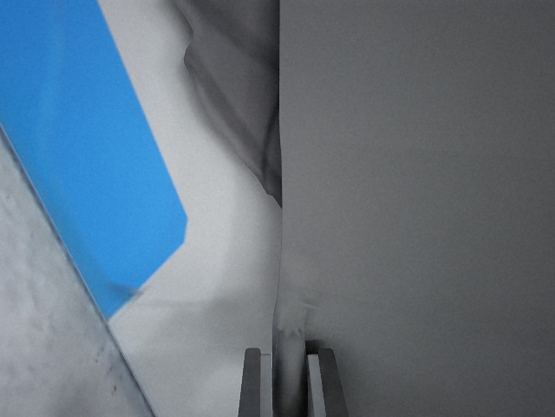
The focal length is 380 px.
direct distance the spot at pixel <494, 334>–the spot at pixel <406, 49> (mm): 71
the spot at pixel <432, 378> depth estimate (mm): 104
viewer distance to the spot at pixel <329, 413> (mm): 95
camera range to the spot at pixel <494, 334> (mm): 95
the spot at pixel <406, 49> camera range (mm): 91
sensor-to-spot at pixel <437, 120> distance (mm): 90
